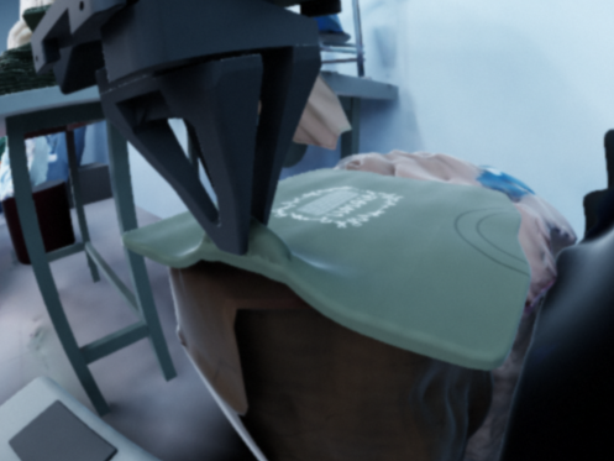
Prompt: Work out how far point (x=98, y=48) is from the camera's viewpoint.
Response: 4.8 inches.

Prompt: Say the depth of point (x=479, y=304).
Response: 4.7 inches.

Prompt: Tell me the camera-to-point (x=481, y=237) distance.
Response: 7.5 inches.

